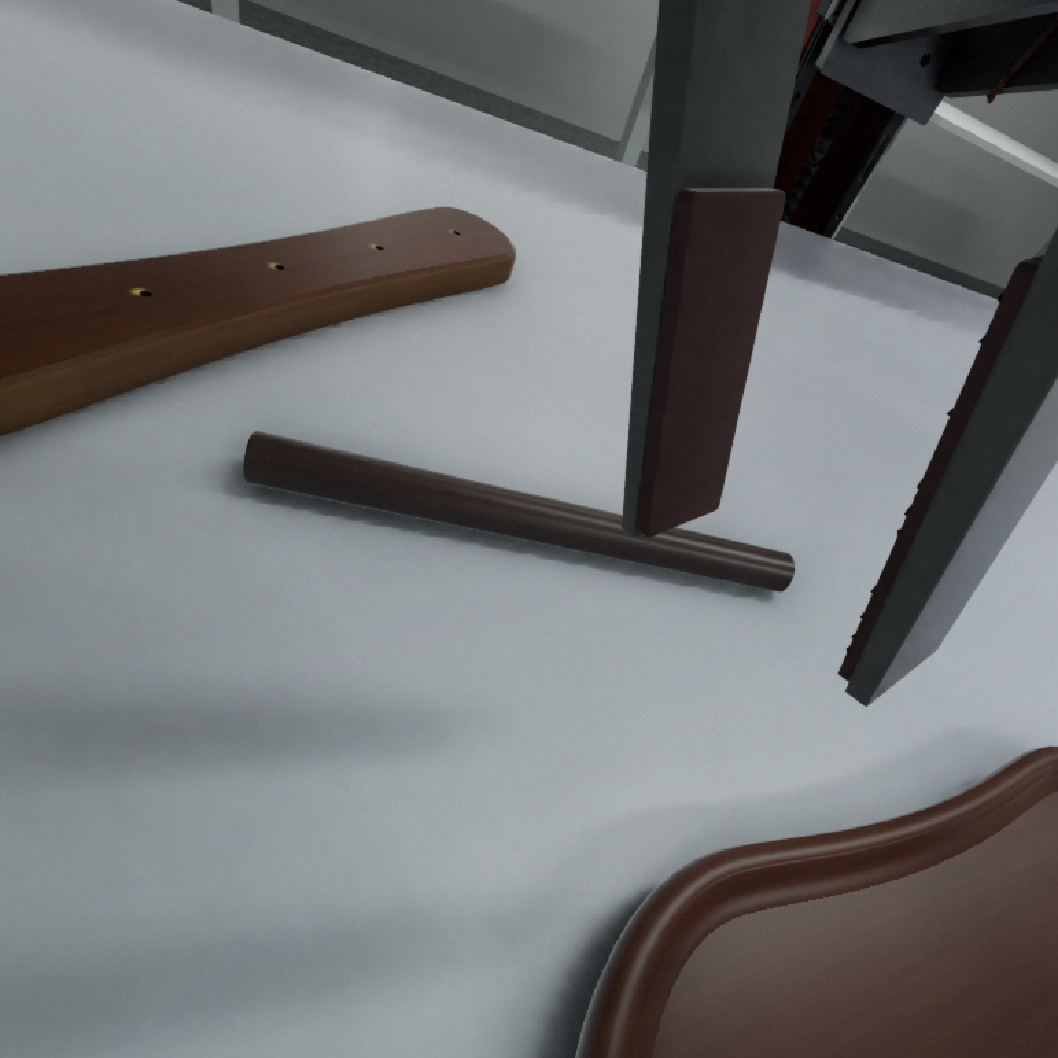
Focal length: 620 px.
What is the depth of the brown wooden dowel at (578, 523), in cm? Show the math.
Actual size ≈ 17.6 cm
Endpoints: (244, 455), (794, 568)
Size in the image = √((794 − 244)² + (568 − 455)²) = 561 px
Distance = focal length × actual size / size in the image = 620 × 17.6 / 561 = 19.5 cm
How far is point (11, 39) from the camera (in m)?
0.28
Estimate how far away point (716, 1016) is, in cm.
12.4
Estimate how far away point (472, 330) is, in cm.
26.9
